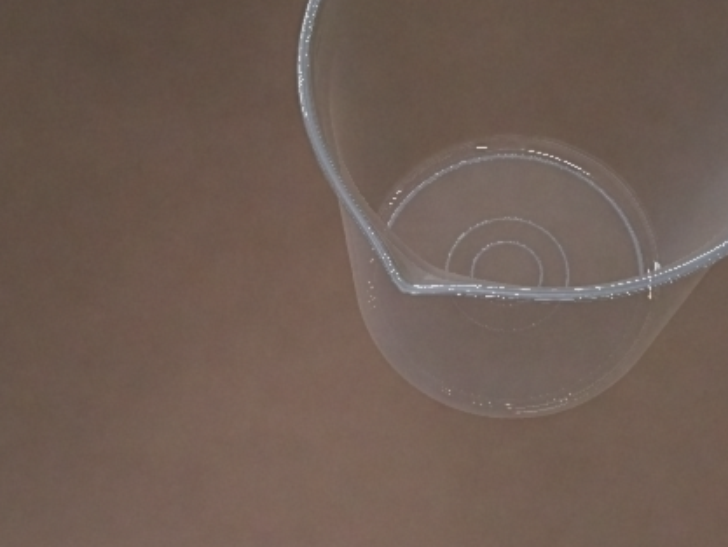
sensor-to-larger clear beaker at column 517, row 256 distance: 241 millimetres
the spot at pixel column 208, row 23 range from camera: 272 millimetres
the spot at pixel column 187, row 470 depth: 230 millimetres
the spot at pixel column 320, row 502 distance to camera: 226 millimetres
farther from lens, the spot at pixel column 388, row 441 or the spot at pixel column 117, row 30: the spot at pixel column 117, row 30
